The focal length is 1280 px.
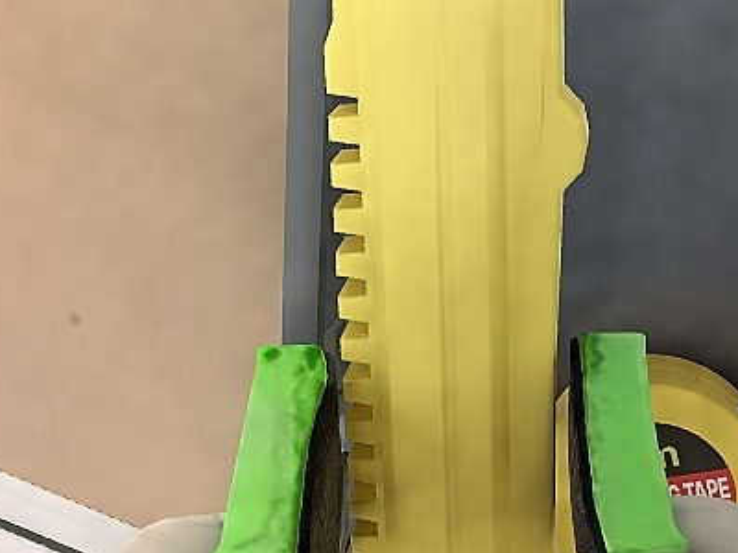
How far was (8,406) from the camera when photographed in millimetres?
357

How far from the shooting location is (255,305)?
12.97 inches

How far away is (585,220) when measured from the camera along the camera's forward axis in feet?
0.98

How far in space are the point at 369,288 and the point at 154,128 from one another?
185mm

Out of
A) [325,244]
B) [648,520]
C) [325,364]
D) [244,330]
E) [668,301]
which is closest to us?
[648,520]

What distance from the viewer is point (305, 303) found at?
7.31 inches

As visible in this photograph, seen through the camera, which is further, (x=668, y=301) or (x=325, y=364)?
(x=668, y=301)

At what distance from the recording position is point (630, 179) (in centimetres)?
29.4

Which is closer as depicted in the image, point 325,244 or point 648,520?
point 648,520

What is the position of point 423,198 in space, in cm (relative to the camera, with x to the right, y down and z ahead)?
(0.6, -0.9, 14.0)

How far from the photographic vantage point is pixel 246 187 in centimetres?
32.0

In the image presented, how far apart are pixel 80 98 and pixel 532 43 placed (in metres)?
0.21

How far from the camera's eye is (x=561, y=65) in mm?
135

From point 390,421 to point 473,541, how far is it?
0.02 m

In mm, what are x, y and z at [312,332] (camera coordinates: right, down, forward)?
(-8, 8, 187)

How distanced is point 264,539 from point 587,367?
0.04 meters

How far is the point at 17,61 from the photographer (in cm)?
32.3

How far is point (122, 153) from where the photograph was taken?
1.065 ft

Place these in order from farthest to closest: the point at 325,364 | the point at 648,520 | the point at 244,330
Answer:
1. the point at 244,330
2. the point at 325,364
3. the point at 648,520

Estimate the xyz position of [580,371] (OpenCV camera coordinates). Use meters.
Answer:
(0.024, 0.011, 0.145)

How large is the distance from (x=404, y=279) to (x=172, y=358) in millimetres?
205

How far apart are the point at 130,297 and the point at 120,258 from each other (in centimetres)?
1.1

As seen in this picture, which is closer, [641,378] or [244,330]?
[641,378]
